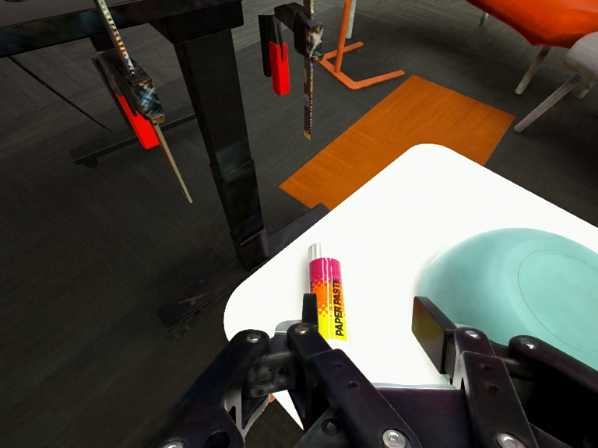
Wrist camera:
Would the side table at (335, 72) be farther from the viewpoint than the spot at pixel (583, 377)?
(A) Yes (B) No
A
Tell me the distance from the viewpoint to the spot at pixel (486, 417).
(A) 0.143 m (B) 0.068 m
B
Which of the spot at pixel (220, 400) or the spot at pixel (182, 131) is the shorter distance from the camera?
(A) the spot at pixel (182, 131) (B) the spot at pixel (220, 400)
B
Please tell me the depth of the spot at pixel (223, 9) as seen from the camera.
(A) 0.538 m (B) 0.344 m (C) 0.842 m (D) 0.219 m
B
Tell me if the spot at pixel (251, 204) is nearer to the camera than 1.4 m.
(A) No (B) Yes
B
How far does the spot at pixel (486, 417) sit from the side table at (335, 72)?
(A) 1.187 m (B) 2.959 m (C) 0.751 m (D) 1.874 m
D
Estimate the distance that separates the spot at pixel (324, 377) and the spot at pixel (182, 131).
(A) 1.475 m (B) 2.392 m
A
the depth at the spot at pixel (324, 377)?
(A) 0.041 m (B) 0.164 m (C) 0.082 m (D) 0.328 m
C
